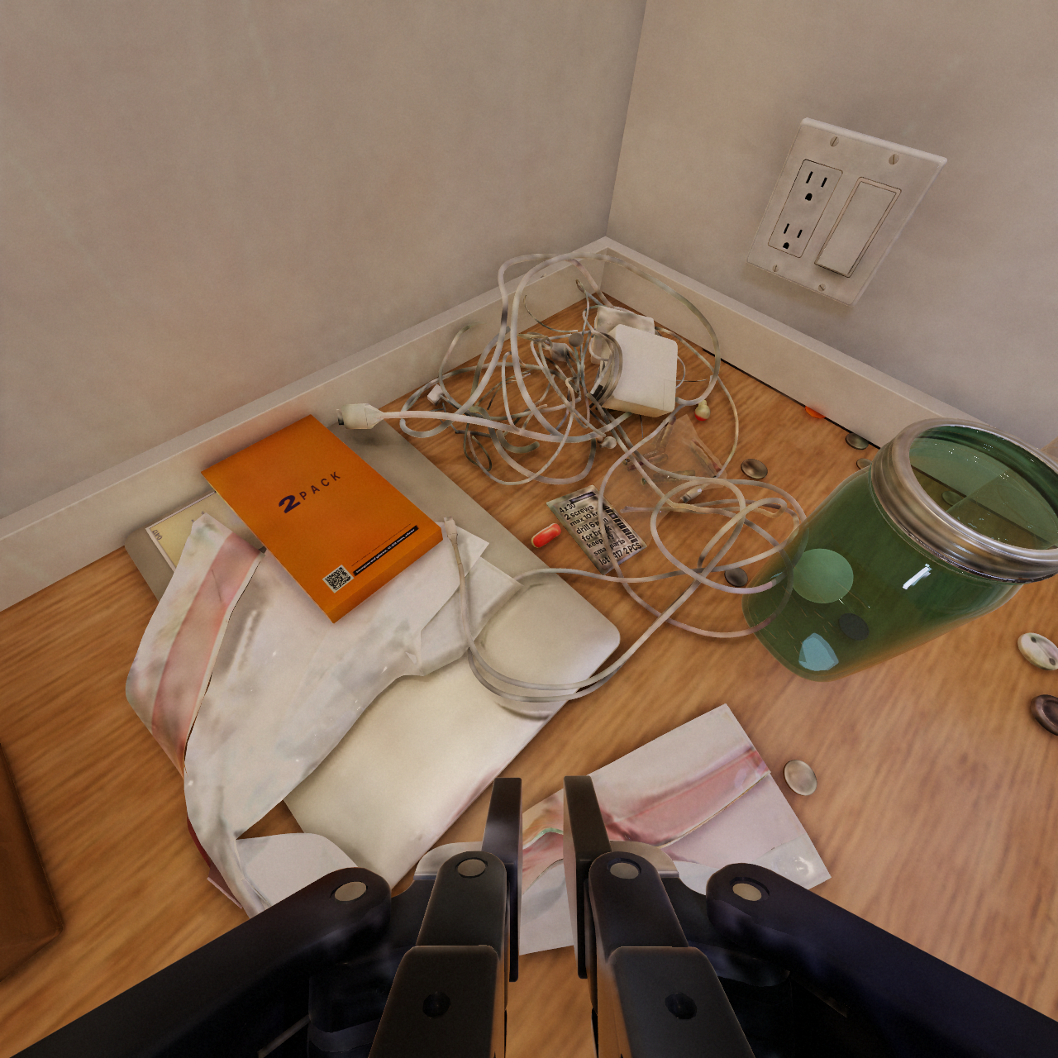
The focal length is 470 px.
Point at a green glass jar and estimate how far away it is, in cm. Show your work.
Location: (918, 570)
Edge pixels: (859, 470), (952, 630)
Size in pixels = sqrt((952 - 859)^2 + (630 - 470)^2) = 185 px
Actual size ≈ 9.1 cm
Depth = focal length * actual size / size in pixels = 470 * 9.1 / 185 = 23.1 cm
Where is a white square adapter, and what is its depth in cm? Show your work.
Location: (650, 388)
Edge pixels: (637, 413), (644, 331)
Size in pixels = sqrt((644 - 637)^2 + (413 - 331)^2) = 82 px
Actual size ≈ 7.5 cm
Depth = focal length * actual size / size in pixels = 470 * 7.5 / 82 = 43.0 cm
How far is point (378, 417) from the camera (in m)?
0.381
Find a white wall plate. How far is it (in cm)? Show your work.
Location: (823, 197)
Edge pixels: (776, 182), (900, 233)
Size in pixels = sqrt((900 - 776)^2 + (233 - 182)^2) = 134 px
Actual size ≈ 10.9 cm
Depth = focal length * actual size / size in pixels = 470 * 10.9 / 134 = 38.2 cm
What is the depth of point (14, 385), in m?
0.271
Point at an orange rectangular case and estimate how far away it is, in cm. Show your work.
Location: (315, 480)
Edge pixels: (269, 552), (368, 464)
Size in pixels = sqrt((368 - 269)^2 + (552 - 464)^2) = 132 px
Actual size ≈ 9.7 cm
Depth = focal length * actual size / size in pixels = 470 * 9.7 / 132 = 34.5 cm
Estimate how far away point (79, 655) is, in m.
0.315
